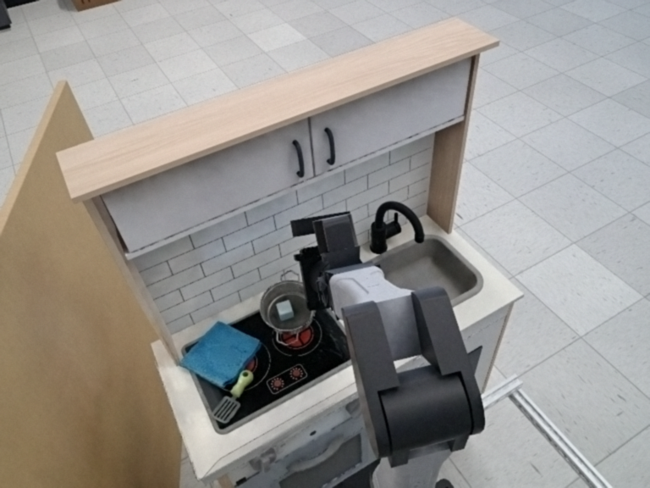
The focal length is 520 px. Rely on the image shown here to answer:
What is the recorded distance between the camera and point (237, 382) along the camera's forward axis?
875 mm

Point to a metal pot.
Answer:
(289, 291)

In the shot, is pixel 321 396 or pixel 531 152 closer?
pixel 321 396

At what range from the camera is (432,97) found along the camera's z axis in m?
0.828

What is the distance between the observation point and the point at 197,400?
0.878 m

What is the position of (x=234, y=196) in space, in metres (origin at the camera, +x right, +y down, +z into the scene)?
(-0.132, -0.069, 0.747)

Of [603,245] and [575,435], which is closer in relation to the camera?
[575,435]

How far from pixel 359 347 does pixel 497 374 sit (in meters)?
1.337

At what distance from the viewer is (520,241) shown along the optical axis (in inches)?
78.13

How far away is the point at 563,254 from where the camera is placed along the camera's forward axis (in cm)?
192.7

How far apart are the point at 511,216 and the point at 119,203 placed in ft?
5.735

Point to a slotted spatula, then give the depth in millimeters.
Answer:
(245, 381), 872 millimeters

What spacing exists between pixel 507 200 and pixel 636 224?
0.487m

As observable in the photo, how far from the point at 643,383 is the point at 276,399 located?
49.87 inches

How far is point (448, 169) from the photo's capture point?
100.6cm

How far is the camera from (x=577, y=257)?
6.280ft

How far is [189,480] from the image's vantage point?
1.452m

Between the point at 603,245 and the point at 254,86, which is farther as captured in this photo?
the point at 603,245

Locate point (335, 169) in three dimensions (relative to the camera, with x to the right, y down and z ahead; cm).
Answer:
(1.7, -11.8, 81.8)

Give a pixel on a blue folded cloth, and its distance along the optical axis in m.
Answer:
(223, 340), 0.943 m
